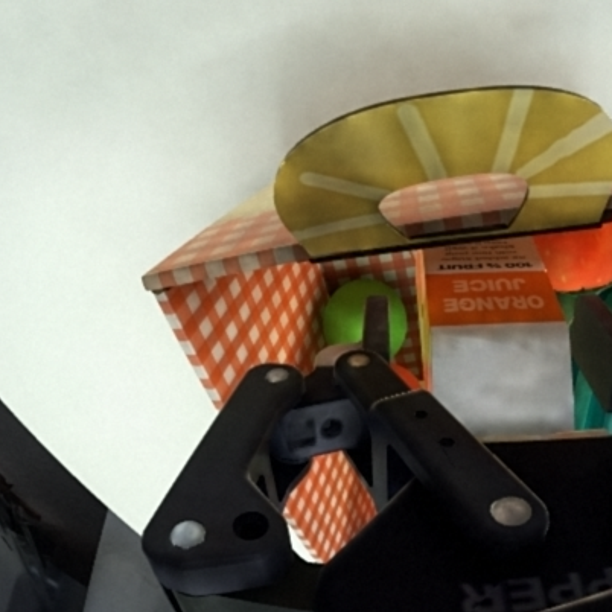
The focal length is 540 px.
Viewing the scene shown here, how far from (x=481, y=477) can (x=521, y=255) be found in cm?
10.2

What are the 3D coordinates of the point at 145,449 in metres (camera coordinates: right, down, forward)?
(-0.120, 0.104, 0.376)

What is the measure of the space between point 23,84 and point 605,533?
0.871ft

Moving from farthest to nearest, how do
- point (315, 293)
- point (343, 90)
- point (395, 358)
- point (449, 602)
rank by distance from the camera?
point (395, 358)
point (315, 293)
point (343, 90)
point (449, 602)

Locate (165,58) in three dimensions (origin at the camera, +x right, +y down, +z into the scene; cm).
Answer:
(-6.1, -10.0, 20.0)

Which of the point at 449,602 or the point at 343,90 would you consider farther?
the point at 343,90

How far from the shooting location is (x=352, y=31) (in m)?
0.186

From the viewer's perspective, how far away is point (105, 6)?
18.7 cm

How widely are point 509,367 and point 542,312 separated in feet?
0.063

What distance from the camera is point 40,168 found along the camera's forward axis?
0.238 meters

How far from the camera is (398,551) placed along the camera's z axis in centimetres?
7.4

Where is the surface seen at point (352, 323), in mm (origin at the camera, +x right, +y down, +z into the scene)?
(19, 7, 224)

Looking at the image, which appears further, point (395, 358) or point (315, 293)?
point (395, 358)

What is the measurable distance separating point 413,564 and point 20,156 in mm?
253

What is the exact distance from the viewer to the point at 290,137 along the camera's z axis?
21.7cm

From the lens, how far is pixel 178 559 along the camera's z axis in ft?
0.241

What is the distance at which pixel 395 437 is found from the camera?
0.303 ft

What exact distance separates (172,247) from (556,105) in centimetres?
20.4

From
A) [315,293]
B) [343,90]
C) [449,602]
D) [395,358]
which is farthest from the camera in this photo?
[395,358]

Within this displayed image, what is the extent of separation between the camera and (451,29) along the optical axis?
0.180 metres

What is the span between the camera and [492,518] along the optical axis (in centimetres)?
6.9

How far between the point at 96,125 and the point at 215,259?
12.8cm

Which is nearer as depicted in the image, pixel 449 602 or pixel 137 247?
pixel 449 602
